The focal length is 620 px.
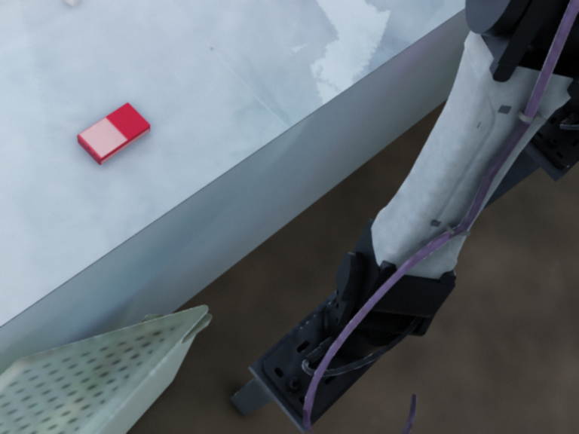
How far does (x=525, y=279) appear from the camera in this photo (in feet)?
4.713

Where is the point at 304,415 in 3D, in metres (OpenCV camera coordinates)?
(0.013, 0.167, 0.519)

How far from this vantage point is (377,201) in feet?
4.658

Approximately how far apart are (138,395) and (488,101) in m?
0.532

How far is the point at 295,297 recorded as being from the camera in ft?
4.195

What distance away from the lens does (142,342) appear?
0.658 meters

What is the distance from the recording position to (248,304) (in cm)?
124.8

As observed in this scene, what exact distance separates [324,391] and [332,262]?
750 millimetres

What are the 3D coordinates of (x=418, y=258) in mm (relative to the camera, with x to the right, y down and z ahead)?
(97, 31, 462)

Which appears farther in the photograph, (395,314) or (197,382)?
(197,382)

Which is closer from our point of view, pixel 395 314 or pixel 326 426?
pixel 395 314

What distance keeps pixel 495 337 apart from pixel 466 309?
0.286 ft

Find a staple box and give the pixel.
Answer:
[112,142]

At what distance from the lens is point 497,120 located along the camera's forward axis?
385mm

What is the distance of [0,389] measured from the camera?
1.994ft

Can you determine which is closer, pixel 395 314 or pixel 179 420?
pixel 395 314

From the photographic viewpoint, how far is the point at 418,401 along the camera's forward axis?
4.125 ft

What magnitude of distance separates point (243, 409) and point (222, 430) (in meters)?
0.062
